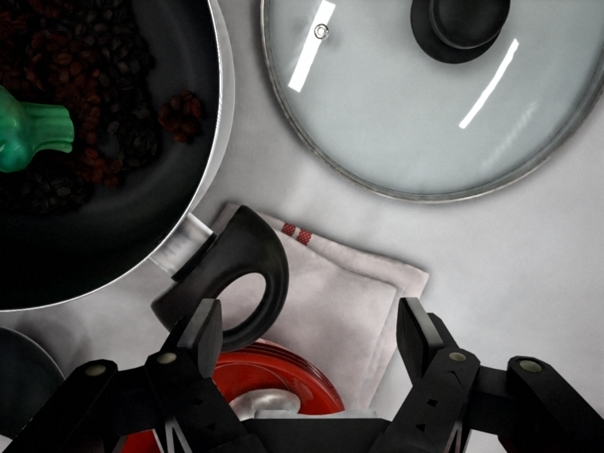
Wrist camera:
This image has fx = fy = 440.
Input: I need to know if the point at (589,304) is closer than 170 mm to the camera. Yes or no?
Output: No.
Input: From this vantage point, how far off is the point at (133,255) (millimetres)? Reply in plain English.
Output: Close to 270 mm.
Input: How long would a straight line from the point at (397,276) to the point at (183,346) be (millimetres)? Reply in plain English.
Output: roughly 231 mm
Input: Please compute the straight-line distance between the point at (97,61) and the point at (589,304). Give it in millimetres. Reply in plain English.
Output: Approximately 414 mm.
